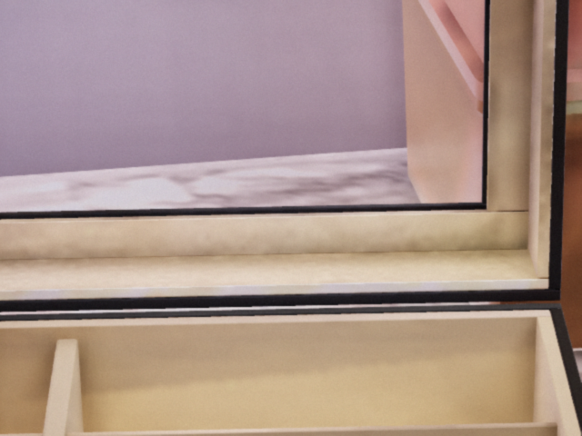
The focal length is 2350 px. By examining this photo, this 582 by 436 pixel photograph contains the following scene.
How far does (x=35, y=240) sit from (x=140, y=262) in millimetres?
36

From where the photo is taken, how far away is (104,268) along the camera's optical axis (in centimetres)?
78.6

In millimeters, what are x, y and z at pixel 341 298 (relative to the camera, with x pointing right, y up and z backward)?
(17, -26, -773)

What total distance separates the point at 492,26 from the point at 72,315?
0.167m

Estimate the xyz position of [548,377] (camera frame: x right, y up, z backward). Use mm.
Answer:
(81, -50, -736)

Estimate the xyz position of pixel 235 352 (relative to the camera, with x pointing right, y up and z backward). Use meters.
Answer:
(-0.018, -0.044, -0.770)

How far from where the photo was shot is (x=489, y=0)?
766mm

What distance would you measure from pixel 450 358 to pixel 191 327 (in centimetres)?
8.6

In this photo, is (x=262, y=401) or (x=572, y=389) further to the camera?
(x=262, y=401)

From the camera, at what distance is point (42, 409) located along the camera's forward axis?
77.8 cm

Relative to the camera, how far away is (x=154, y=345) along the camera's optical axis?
769 mm

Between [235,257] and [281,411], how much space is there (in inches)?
2.16

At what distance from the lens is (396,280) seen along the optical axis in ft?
2.535

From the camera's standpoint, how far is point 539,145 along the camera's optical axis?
2.482 ft

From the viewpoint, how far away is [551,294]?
0.774 m

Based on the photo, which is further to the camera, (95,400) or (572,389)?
(95,400)

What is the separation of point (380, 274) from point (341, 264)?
0.016 meters

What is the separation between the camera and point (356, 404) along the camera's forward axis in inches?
30.69

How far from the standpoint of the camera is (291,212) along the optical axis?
31.17 inches

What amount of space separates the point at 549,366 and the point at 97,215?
16.3 cm
